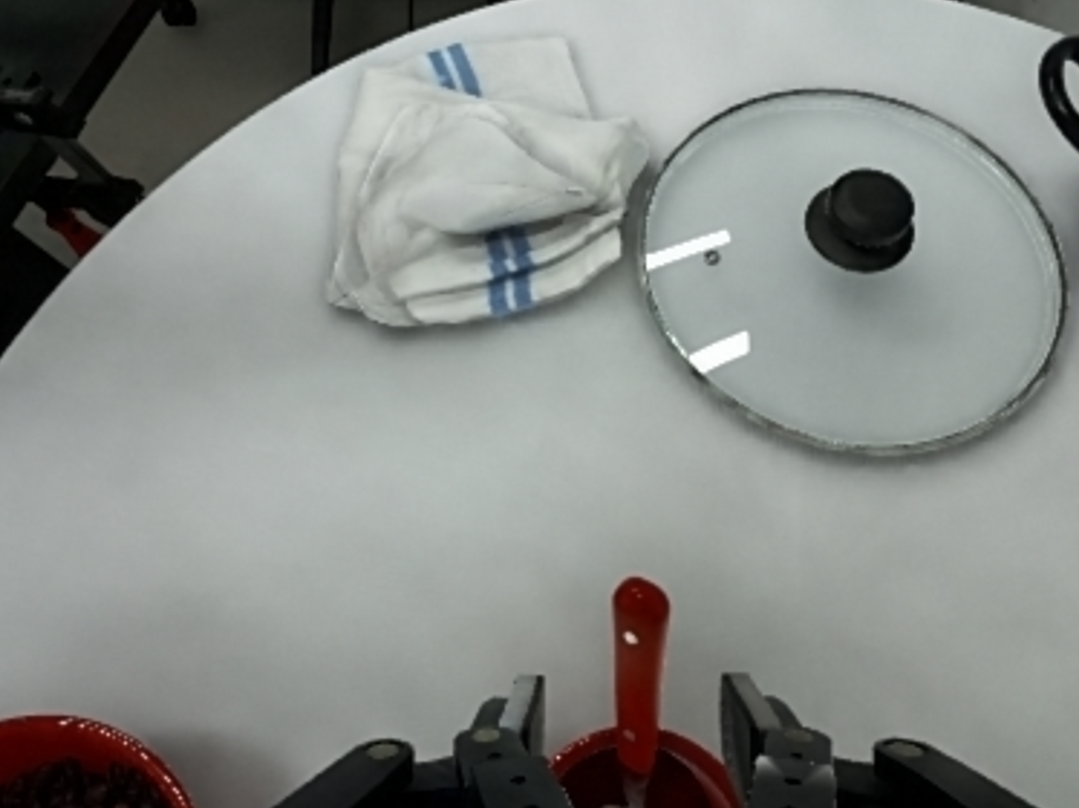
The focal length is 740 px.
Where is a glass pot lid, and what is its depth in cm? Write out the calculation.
Location: (918, 330)
Edge pixels: (655, 173), (1049, 370)
Size in pixels = sqrt((1049 - 655)^2 + (370 - 173)^2) = 441 px
True size ≈ 24.6 cm
Depth = focal length * true size / size in pixels = 740 * 24.6 / 441 = 41.3 cm
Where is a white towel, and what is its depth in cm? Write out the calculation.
Location: (494, 189)
Edge pixels: (337, 180), (634, 180)
Size in pixels = 634 - 337 = 297 px
True size ≈ 18.2 cm
Depth = focal length * true size / size in pixels = 740 * 18.2 / 297 = 45.3 cm
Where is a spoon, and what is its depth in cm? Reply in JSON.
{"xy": [639, 601], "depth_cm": 21.0}
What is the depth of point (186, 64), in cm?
153.9
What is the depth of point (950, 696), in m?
0.342
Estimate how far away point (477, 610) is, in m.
0.359
